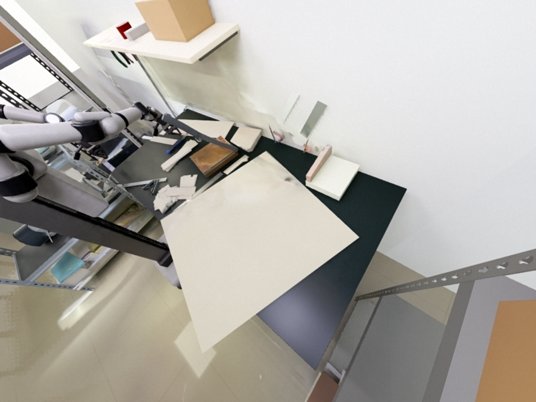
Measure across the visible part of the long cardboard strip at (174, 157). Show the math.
Physical size ≈ 25.2 cm
Opposite edges: (163, 167), (196, 141)
Apparent size = √((196 - 163)² + (167 - 141)²) = 42 px
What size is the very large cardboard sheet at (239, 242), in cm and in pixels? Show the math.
Physical size ≈ 66.9 cm
Opposite edges: (181, 286), (309, 191)
Apparent size = √((309 - 181)² + (286 - 191)²) = 159 px
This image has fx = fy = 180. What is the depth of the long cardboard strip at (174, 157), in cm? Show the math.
Distance = focal length · physical size / apparent size = 180 · 25.2 / 42 = 108.0 cm
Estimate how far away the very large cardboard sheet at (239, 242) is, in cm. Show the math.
Distance = focal length · physical size / apparent size = 180 · 66.9 / 159 = 75.7 cm
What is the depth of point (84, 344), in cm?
149.7
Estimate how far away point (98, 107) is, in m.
1.468
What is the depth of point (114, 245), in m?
1.080
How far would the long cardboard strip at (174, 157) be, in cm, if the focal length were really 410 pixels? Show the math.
Distance = focal length · physical size / apparent size = 410 · 25.2 / 42 = 246.0 cm
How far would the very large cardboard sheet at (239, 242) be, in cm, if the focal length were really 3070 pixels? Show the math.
Distance = focal length · physical size / apparent size = 3070 · 66.9 / 159 = 1291.7 cm
